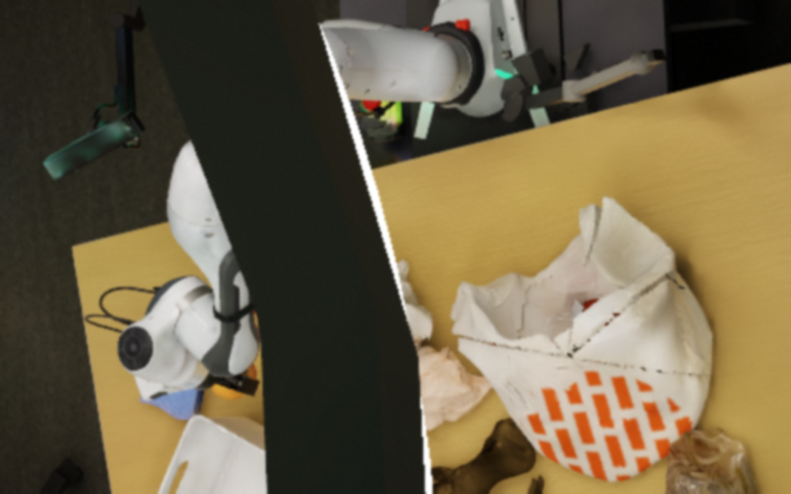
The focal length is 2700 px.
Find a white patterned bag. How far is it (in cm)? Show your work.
Position in the image: (555, 411)
Edges: (546, 268), (662, 458)
Size in the image = sqrt((662 - 546)^2 + (458 - 268)^2) = 223 px
Physical size: about 35.6 cm
Distance = focal length * physical size / size in the image = 2700 * 35.6 / 223 = 431.0 cm
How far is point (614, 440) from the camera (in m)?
4.21
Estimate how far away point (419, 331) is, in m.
4.38
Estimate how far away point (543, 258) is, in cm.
433.8
